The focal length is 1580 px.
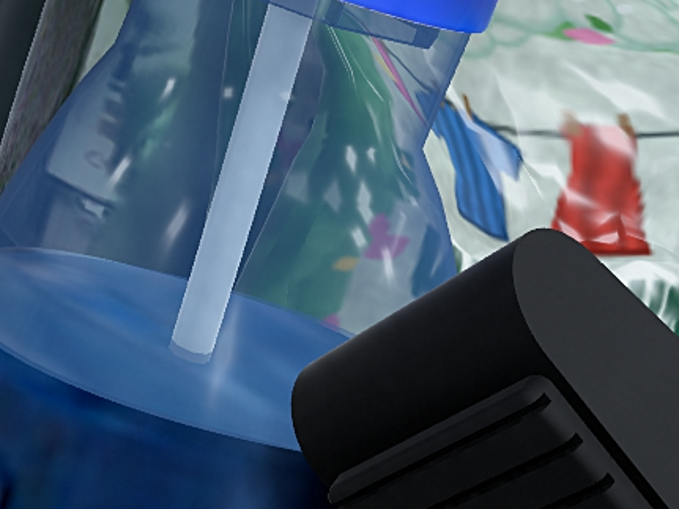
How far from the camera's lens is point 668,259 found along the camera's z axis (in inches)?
16.20

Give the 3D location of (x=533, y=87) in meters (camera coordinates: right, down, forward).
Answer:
(0.048, -0.042, 0.409)

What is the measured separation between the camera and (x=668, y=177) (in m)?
0.411

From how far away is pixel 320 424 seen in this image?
119 mm

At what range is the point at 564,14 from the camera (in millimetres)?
420

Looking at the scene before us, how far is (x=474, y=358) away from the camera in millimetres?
109

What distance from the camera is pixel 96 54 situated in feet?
1.679

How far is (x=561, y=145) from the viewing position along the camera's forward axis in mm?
408

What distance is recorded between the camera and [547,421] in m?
0.106

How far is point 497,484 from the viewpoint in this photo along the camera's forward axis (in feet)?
0.362
